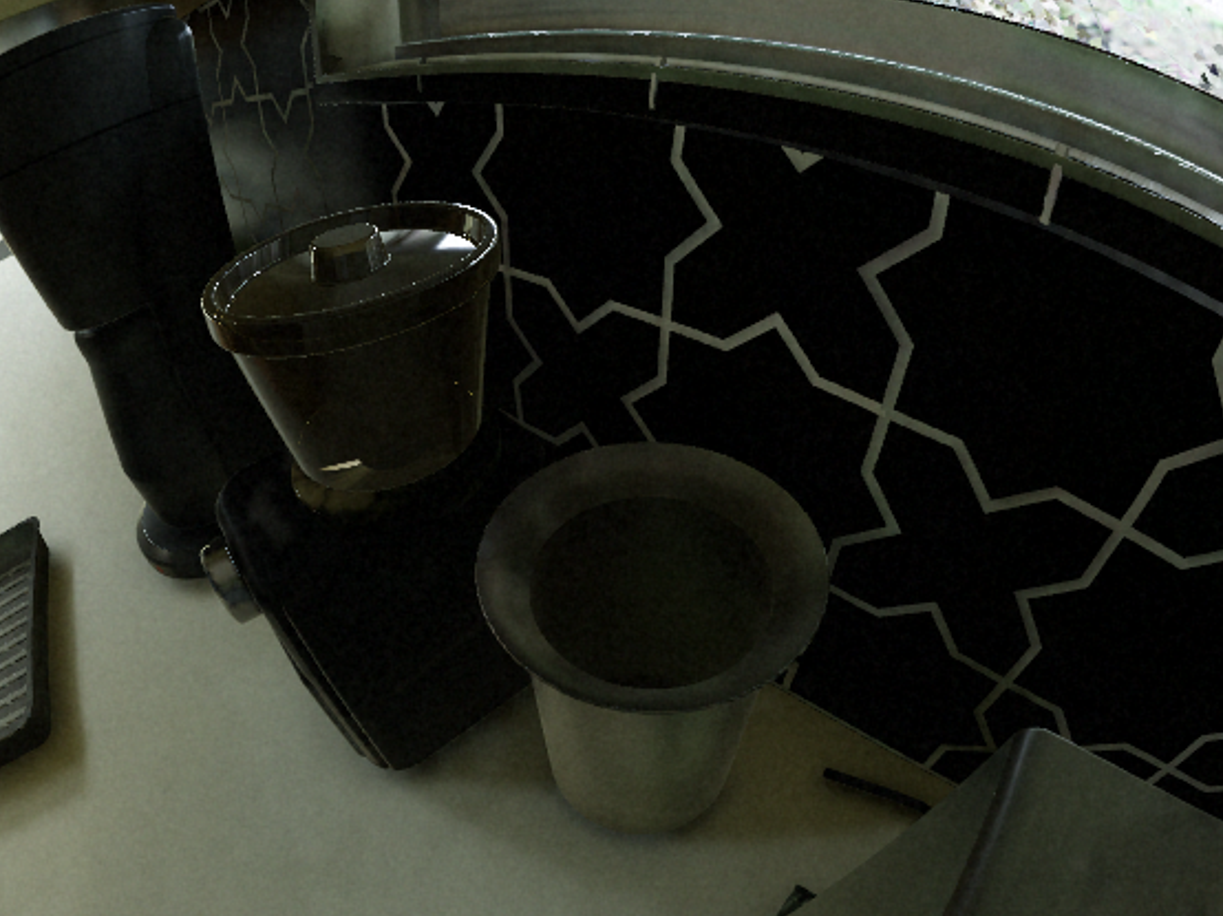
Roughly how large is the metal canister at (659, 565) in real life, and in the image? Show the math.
Real size ≈ 15.6 cm
Edge pixels: (547, 749), (726, 456)
Size in the image = √((726 - 547)² + (749 - 456)²) = 343 px
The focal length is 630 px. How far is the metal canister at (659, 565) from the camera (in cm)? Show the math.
Distance = focal length × real size / size in the image = 630 × 15.6 / 343 = 28.7 cm
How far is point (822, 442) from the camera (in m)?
0.264
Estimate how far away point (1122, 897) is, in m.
0.068
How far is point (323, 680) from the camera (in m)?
0.258
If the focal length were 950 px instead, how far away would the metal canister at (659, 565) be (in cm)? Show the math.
Distance = focal length × real size / size in the image = 950 × 15.6 / 343 = 43.2 cm
